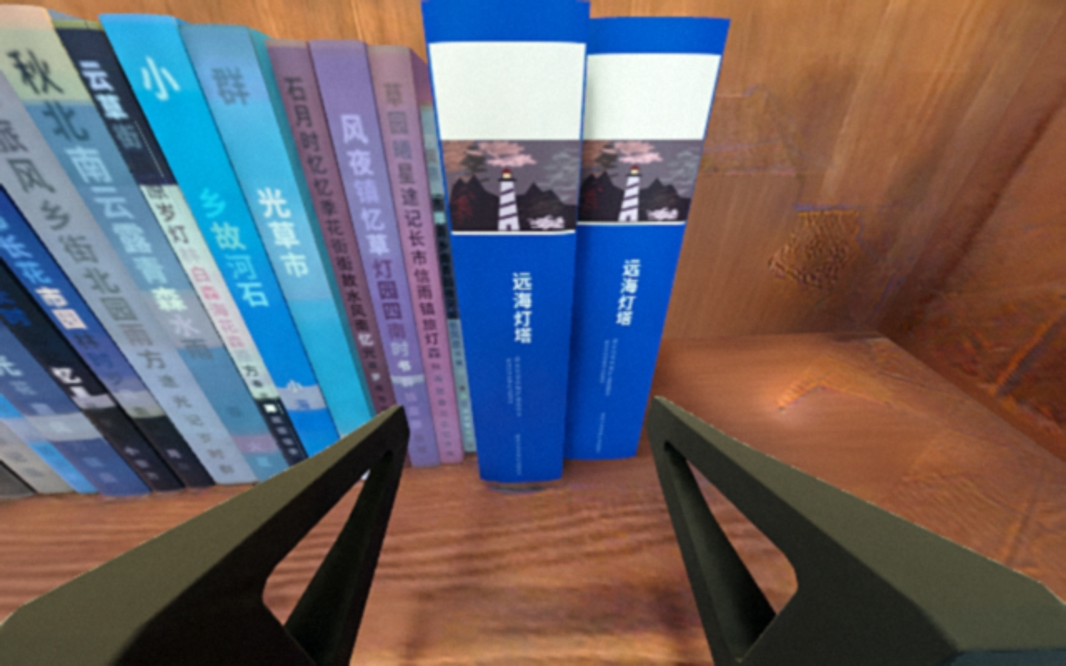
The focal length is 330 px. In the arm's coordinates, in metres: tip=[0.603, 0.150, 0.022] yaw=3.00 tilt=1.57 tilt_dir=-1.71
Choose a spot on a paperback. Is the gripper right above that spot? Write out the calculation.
Paperback: pixel (244, 65)
Spot straight below the gripper: (529, 560)
Gap right in the picture ≈ -0.089 m
Gap up in the picture ≈ 0.047 m
Picture right, in the arm's axes = (cos(yaw), sin(yaw)) = (cos(3.00), sin(3.00)) = (-0.990, 0.141)
Picture up, in the arm's axes = (-sin(yaw), cos(yaw)) = (-0.141, -0.990)
Move = gap right × picture right + gap up × picture up = -0.089 × (-0.990, 0.141) + 0.047 × (-0.141, -0.990) = (0.081, -0.059) m
Target = tip + move = (0.603, 0.150) + (0.081, -0.059) = (0.684, 0.091) m
Distance to move = √(0.081² + (-0.059)²) = 0.100 m
Lined up (within 0.02 m)? 0.100 ≥ 0.02, so no
